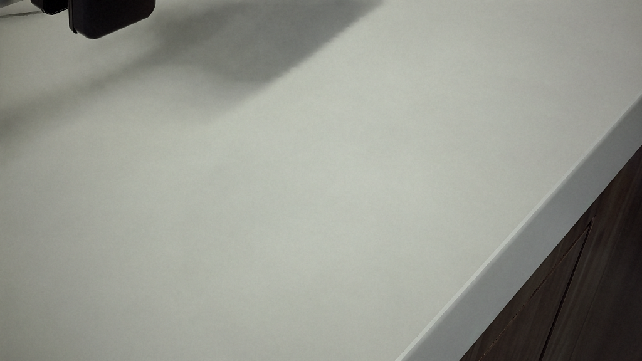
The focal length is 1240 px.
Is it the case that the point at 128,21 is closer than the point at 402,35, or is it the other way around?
the point at 128,21

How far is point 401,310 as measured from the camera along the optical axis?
0.308m

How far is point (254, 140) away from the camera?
13.84 inches

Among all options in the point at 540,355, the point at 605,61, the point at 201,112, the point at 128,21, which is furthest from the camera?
the point at 540,355

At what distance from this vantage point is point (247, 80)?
373 mm

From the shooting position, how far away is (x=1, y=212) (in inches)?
12.40

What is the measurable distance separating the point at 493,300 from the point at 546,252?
0.041m

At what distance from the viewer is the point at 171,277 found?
30.5 centimetres

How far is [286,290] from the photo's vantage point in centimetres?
30.7

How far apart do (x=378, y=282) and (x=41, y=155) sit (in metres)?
0.098

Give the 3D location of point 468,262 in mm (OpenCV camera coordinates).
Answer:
(38, 22, 324)

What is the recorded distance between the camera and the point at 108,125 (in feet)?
1.141

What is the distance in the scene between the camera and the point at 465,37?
40.9 cm

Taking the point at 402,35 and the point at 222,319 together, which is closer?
the point at 222,319

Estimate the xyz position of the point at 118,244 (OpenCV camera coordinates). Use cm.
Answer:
(-5.1, 1.6, 31.2)

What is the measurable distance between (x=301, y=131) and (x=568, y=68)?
0.100 m

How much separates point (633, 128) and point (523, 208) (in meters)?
0.086

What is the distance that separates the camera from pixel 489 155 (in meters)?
0.361

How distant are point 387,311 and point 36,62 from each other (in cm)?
13.4

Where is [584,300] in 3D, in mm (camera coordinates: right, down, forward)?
(123, 56, 581)

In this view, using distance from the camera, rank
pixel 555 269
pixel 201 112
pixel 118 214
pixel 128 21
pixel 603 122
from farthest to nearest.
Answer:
pixel 555 269 > pixel 603 122 > pixel 201 112 > pixel 118 214 > pixel 128 21

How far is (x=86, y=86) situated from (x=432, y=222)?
10.9 centimetres

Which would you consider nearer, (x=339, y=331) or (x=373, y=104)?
(x=339, y=331)
